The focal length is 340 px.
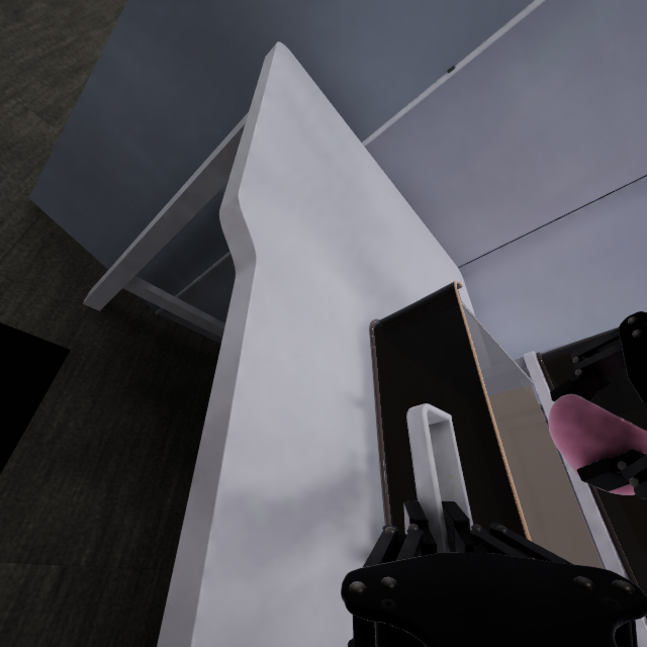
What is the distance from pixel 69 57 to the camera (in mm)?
1113

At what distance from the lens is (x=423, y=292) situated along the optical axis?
51.7 cm

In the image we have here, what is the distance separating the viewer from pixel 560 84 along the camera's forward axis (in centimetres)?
52.4

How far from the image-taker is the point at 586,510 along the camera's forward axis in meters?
0.271

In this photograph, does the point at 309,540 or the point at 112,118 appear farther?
the point at 112,118

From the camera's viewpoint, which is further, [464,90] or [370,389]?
[464,90]

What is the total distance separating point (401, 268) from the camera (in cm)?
48.3

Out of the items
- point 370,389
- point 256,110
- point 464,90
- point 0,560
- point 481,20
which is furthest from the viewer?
point 0,560

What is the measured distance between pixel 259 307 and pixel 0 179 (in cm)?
100.0

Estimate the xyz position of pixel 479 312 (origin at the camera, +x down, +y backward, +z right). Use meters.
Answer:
(-0.024, -0.759, 0.347)

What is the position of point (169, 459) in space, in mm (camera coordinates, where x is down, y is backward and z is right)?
(343, -861, -389)

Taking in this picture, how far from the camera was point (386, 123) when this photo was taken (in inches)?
22.35

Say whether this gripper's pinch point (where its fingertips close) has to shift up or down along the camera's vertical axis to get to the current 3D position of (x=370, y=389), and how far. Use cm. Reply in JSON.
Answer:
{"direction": "up", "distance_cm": 4.3}

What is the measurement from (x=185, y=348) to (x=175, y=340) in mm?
38

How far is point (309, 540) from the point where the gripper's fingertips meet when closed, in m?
0.063

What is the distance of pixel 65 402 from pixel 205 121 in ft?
2.148

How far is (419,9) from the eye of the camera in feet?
1.570

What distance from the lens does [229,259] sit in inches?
32.28

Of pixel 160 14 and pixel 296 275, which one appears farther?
pixel 160 14

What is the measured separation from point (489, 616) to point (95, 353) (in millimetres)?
946

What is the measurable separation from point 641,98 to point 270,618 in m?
0.815

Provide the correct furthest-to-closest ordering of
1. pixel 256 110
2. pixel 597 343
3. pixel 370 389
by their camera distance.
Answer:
pixel 256 110
pixel 370 389
pixel 597 343

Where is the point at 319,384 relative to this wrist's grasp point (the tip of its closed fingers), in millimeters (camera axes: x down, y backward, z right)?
(-56, -67, -56)

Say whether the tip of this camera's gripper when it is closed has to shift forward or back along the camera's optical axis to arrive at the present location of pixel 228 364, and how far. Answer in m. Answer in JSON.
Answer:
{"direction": "forward", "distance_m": 0.027}

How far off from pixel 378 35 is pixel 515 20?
0.183m

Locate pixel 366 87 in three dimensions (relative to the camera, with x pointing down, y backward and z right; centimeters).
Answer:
(-37.8, -54.7, 6.9)

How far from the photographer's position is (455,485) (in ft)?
0.630
